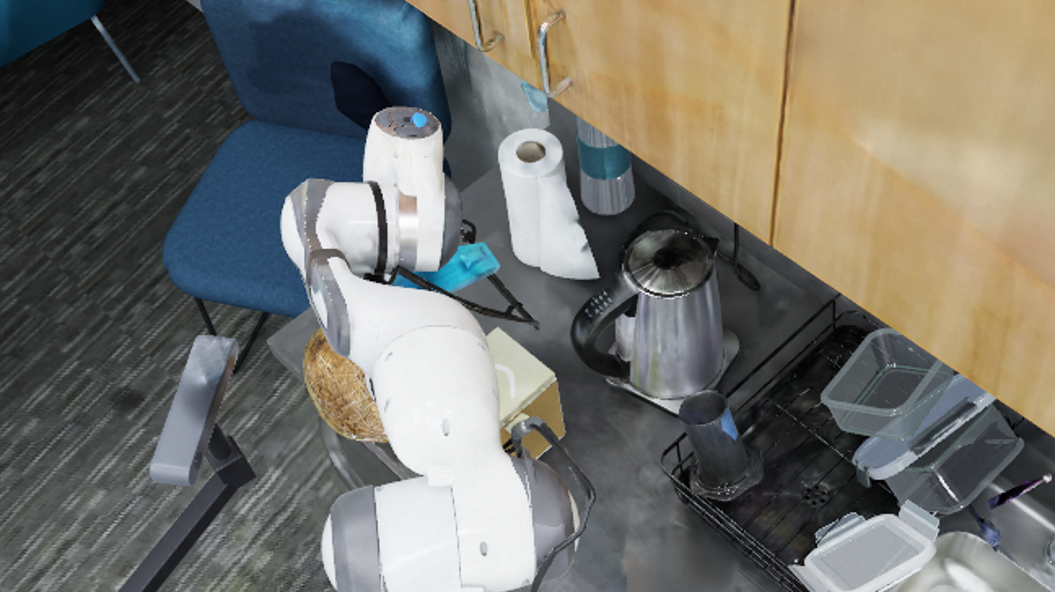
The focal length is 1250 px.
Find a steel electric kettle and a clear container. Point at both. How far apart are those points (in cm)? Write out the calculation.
Steel electric kettle: pixel (673, 291), depth ≈ 159.5 cm
Clear container: pixel (855, 397), depth ≈ 167.3 cm
Offset across the image ≈ 28.3 cm
Depth offset = 167.3 - 159.5 = 7.8 cm
Total distance = sqrt(offset across the image^2 + depth offset^2) = sqrt(28.3^2 + 7.8^2) = 29.4 cm
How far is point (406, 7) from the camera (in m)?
2.37
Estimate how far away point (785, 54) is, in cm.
107.4
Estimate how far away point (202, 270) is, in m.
2.46
